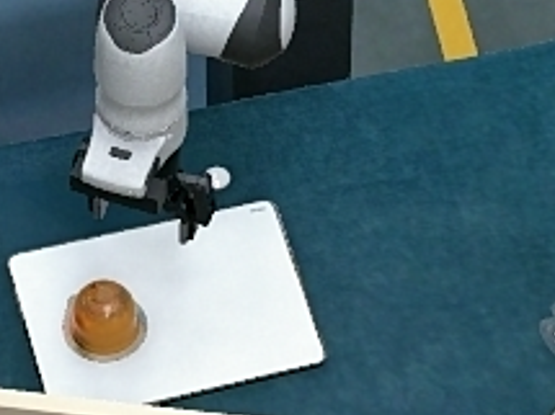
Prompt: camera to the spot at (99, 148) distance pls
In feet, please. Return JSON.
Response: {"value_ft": 11.2}

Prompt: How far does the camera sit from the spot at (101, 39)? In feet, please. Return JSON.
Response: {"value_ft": 11.0}

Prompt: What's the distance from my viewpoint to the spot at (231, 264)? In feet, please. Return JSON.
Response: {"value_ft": 12.3}

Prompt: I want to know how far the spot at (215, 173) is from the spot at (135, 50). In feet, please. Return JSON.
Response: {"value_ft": 1.7}

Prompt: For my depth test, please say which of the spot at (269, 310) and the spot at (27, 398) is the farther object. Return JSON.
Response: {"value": "spot at (269, 310)"}

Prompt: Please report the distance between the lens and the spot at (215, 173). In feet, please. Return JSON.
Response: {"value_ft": 12.5}

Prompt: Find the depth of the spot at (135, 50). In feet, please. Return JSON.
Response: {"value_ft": 10.9}

